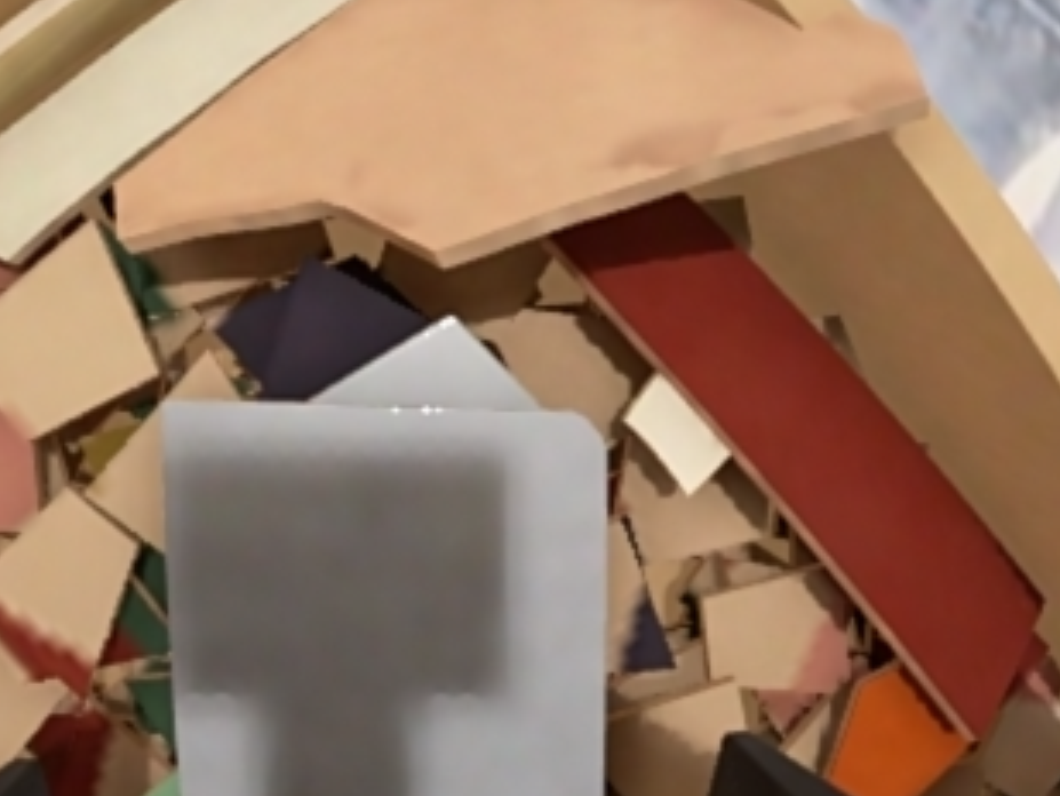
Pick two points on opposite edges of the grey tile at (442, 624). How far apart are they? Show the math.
Real size ≈ 6.4 cm
Edge pixels: (168, 624), (606, 624)
Size in pixels = 606 - 168 = 438 px
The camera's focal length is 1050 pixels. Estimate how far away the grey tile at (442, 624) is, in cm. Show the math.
Depth = focal length * real size / size in pixels = 1050 * 6.4 / 438 = 15.3 cm
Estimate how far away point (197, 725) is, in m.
0.150
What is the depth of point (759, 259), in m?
0.187
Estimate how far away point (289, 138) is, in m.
0.140
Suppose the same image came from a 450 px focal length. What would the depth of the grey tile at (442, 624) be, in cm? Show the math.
Depth = focal length * real size / size in pixels = 450 * 6.4 / 438 = 6.6 cm
